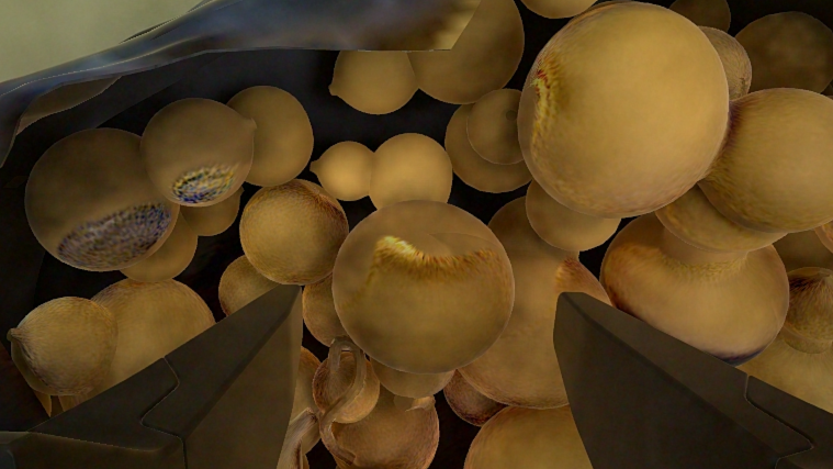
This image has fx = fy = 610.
Could you tell me the width of the gourd at 389,298?
about 3.4 cm
Could you estimate how far the gourd at 389,298 is from the camera?
about 10.9 cm
